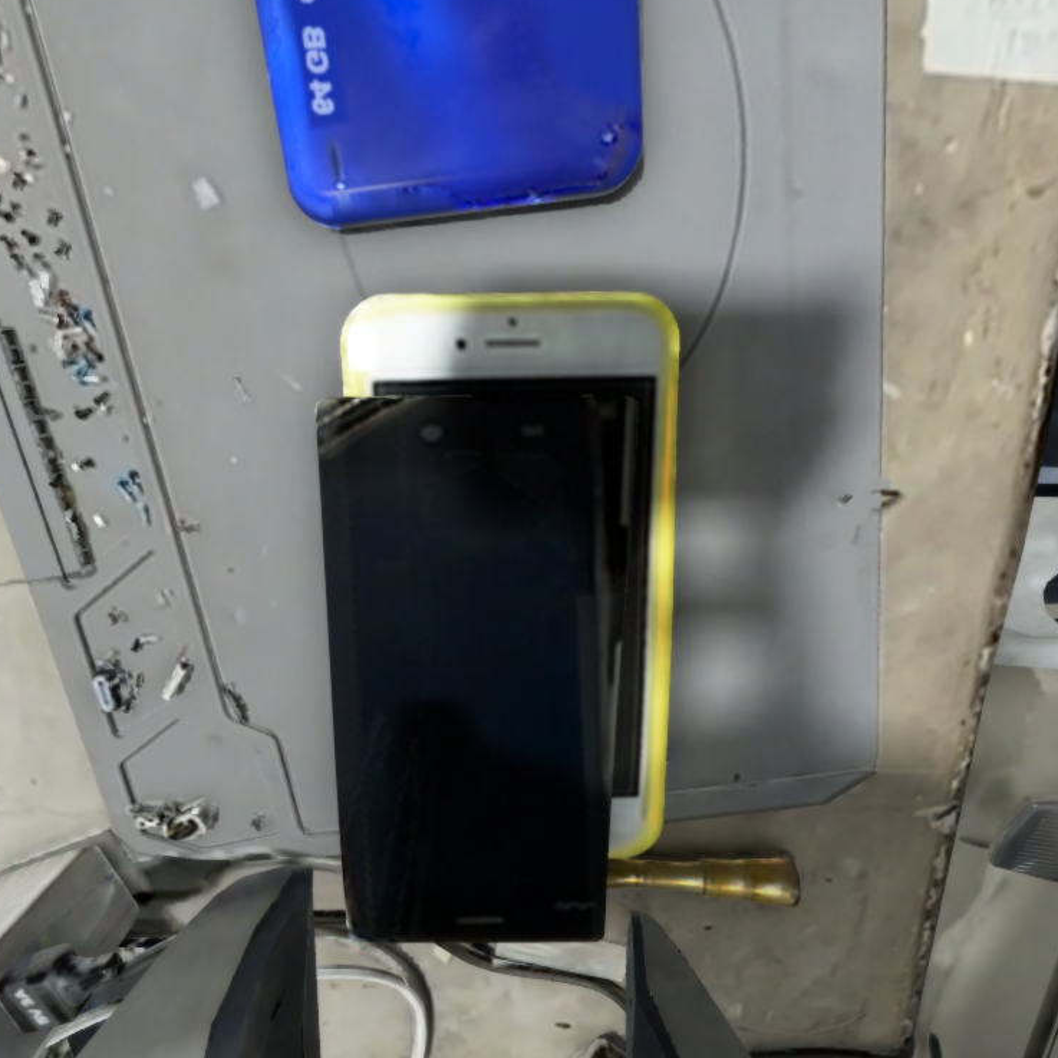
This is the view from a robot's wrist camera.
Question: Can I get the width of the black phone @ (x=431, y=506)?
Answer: ~0.07 meters

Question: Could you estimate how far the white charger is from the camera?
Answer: ~0.13 meters

